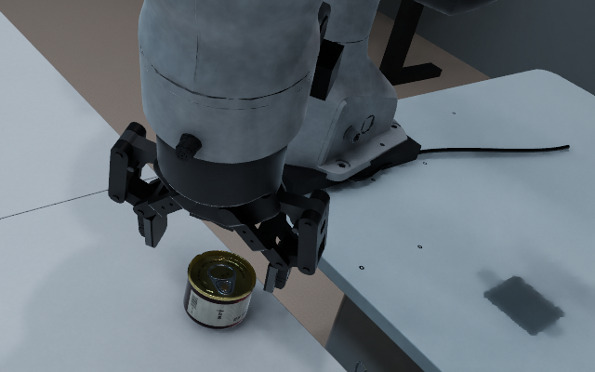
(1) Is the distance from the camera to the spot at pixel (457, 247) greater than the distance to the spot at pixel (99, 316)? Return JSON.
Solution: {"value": true}
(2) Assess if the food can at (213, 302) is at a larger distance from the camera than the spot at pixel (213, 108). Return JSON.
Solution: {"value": true}
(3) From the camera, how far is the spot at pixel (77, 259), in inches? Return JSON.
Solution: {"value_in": 21.5}
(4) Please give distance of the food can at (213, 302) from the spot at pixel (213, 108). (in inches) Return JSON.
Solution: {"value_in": 8.9}
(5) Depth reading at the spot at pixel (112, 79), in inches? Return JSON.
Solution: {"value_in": 91.8}
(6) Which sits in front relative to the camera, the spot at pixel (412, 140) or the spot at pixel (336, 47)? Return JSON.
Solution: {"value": "spot at pixel (336, 47)"}
